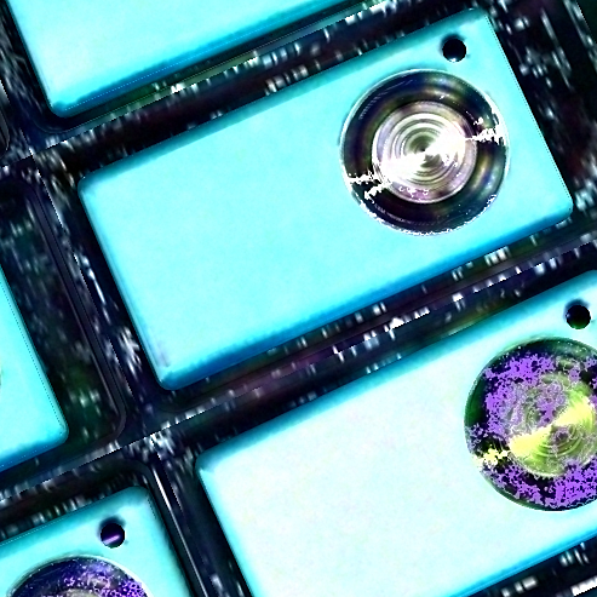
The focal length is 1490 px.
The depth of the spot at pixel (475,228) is 34.5 cm.
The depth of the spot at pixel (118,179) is 35.2 cm.
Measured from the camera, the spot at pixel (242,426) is 35.0 cm away.
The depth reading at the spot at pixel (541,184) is 34.5 cm.
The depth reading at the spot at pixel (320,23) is 35.0 cm.
